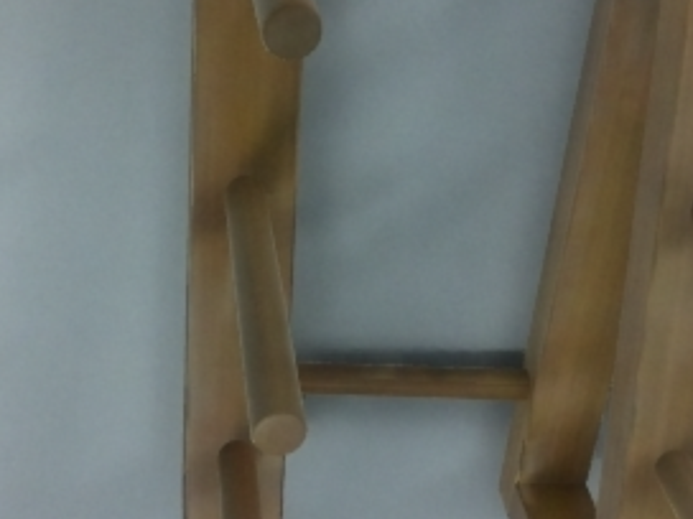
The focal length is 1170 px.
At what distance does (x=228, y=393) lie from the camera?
9.85 inches

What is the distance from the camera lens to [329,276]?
1.077 ft

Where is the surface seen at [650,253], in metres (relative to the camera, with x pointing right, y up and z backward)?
(0.064, 0.001, -0.257)

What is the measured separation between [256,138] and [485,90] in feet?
0.292

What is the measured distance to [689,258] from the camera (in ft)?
0.840

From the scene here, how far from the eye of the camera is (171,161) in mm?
307

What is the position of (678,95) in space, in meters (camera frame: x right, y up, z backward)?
(0.067, 0.033, -0.248)

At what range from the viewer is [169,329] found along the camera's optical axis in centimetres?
33.1

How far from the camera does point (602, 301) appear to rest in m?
0.323

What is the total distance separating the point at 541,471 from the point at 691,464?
3.54 inches

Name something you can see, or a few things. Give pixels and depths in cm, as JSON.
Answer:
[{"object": "wooden plate rack", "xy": [628, 332], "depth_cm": 26.8}]

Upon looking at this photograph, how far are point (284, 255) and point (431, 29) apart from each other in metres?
0.084

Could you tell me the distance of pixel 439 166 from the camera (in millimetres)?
316

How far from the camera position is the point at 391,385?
33.4 centimetres
